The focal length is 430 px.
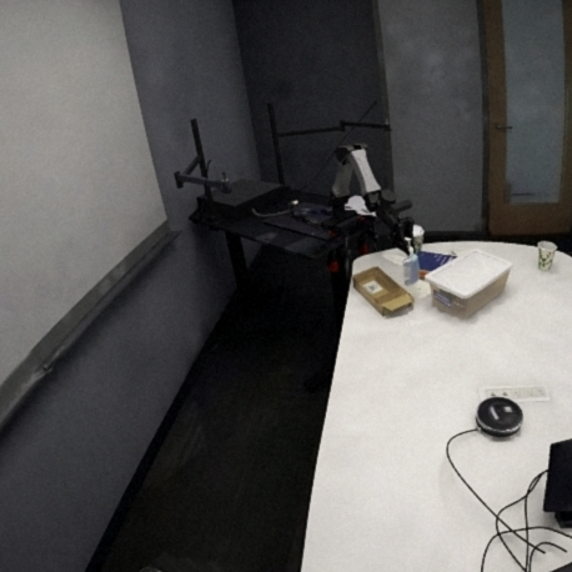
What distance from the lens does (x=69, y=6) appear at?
1.33m

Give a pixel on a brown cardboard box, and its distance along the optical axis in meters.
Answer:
(386,292), 1.609 meters

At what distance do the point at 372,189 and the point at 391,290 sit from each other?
393mm

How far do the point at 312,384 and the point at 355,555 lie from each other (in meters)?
1.44

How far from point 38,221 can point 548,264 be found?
2.02m

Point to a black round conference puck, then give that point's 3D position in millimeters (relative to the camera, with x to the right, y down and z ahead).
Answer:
(492, 411), at (555, 334, 1042)

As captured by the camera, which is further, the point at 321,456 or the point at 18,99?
the point at 18,99

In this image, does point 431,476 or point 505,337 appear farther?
point 505,337

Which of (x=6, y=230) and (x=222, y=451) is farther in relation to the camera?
(x=222, y=451)

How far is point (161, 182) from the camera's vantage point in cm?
219.1

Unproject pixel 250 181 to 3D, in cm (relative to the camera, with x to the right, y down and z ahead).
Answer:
(-21.8, -63.8, 260.2)

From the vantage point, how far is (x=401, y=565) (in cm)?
76.1

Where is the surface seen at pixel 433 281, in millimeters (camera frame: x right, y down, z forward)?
(532, -18, 1502)

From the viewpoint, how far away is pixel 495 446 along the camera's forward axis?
0.98 m

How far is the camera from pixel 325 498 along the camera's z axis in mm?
948

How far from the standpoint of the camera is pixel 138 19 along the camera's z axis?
1.85 m

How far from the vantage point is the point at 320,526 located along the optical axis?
88.2 centimetres

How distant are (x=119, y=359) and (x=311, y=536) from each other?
1.25 m

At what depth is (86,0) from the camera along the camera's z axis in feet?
4.68
